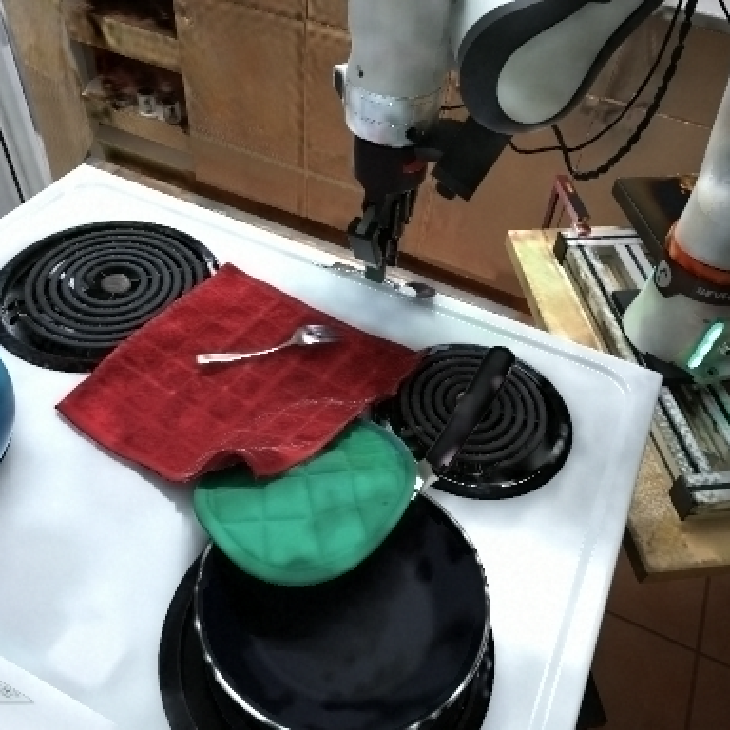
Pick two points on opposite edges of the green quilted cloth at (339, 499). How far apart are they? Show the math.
Real span ~ 16.4 cm
Edge pixels: (216, 545), (416, 472)
Apparent span = sqrt((416 - 216)**2 + (545 - 472)**2) = 213 px
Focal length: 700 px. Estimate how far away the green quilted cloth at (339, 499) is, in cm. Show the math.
Depth = focal length * real span / apparent span = 700 * 16.4 / 213 = 53.9 cm
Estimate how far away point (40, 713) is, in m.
0.314
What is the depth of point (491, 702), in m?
0.502
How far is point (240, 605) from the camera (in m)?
0.516
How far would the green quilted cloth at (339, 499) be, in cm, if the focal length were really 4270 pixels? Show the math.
Depth = focal length * real span / apparent span = 4270 * 16.4 / 213 = 328.8 cm
